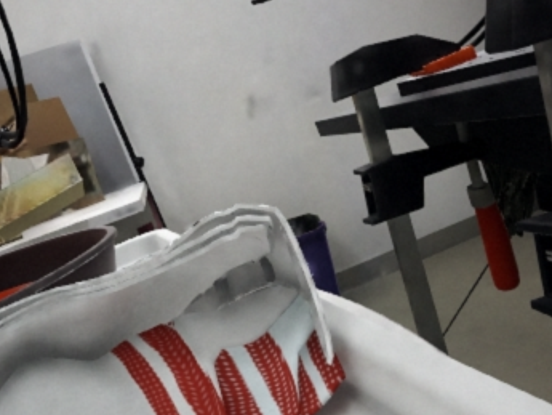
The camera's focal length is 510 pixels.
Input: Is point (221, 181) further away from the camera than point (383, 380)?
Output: yes
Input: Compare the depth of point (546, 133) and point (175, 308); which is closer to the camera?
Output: The nearer to the camera, of point (546, 133) and point (175, 308), is point (175, 308).
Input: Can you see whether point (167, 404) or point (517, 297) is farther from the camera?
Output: Of point (167, 404) and point (517, 297), the more remote from the camera is point (517, 297).
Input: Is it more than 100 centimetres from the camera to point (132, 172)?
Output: yes
